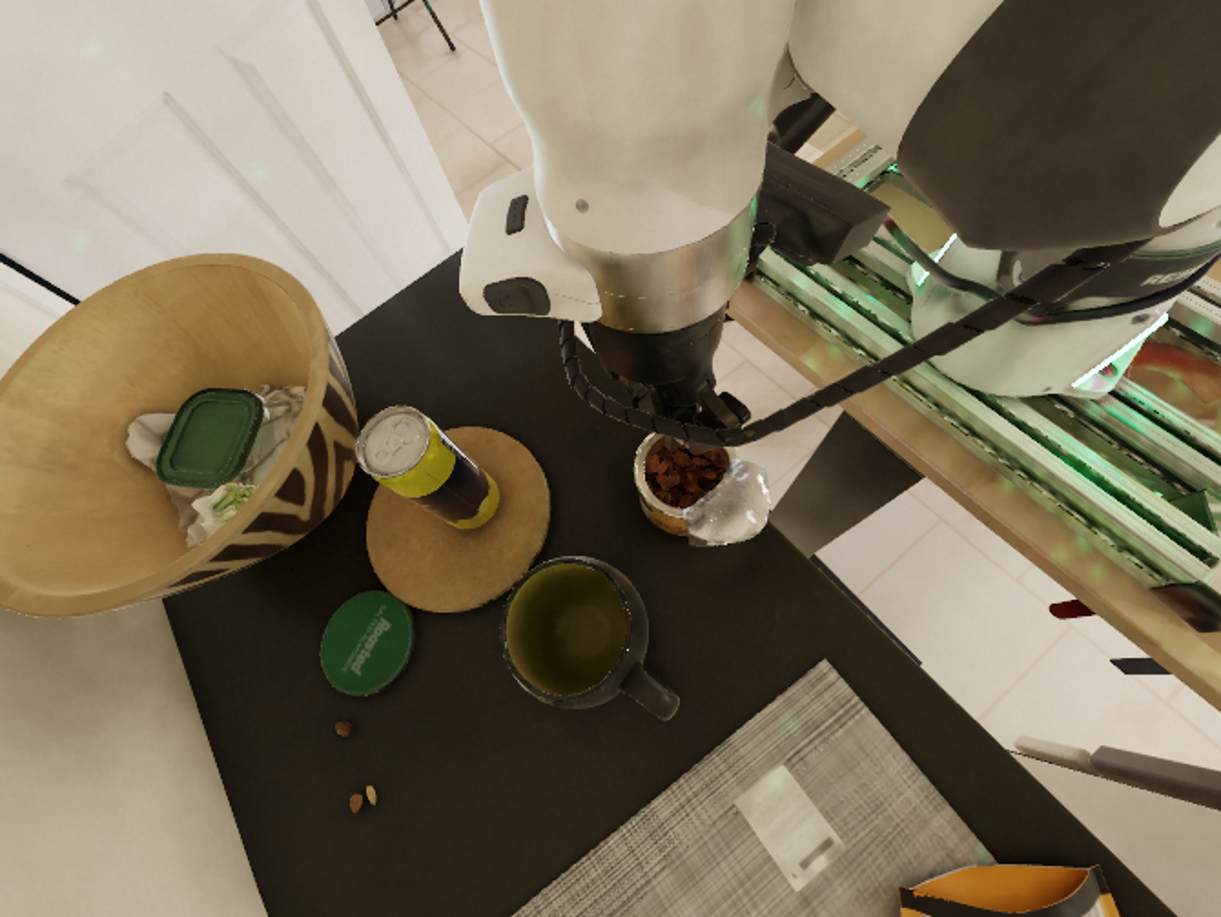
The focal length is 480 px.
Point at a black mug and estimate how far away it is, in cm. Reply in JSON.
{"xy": [587, 611], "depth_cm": 40.5}
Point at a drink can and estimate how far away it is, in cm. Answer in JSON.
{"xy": [445, 469], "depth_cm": 34.7}
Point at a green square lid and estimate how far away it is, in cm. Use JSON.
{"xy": [214, 443], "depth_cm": 43.1}
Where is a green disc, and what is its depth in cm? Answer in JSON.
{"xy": [359, 624], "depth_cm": 43.3}
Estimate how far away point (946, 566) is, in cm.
106.2
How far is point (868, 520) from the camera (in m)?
1.121
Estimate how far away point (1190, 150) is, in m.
0.089
